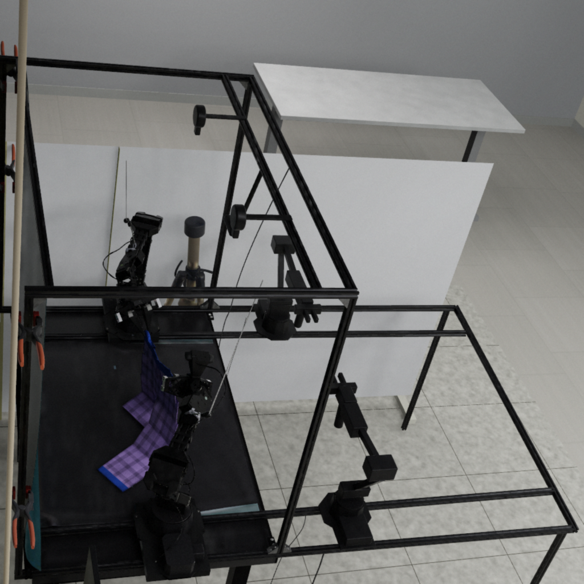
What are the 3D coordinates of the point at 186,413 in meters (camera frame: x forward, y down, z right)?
(2.668, 0.343, -0.296)

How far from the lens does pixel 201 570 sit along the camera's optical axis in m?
2.751

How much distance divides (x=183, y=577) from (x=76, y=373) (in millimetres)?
949

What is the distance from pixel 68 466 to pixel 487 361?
1.742 m

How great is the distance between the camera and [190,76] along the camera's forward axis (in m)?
3.141

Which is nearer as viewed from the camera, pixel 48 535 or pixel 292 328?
pixel 48 535

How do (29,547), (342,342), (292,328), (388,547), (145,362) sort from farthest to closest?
(292,328)
(145,362)
(388,547)
(29,547)
(342,342)

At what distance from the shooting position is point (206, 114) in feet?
9.487

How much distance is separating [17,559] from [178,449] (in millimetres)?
542

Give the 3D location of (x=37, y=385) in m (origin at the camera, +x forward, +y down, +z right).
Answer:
(2.368, 0.234, -0.635)

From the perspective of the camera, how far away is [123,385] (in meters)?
3.361

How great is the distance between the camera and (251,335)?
12.148ft

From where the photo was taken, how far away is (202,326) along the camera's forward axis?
371.2 cm

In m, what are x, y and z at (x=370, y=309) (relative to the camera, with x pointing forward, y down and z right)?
(4.008, 0.076, 0.334)

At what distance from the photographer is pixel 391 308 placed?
4.025 metres

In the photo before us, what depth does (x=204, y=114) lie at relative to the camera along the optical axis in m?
2.857

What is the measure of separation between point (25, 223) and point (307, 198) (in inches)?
37.44

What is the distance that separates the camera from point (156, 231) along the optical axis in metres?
3.352

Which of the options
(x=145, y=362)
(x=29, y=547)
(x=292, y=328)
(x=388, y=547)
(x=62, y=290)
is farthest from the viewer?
(x=292, y=328)

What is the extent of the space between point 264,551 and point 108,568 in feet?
1.548

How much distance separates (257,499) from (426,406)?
6.001ft

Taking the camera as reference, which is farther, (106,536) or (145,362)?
(145,362)

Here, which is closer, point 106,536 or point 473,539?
point 106,536
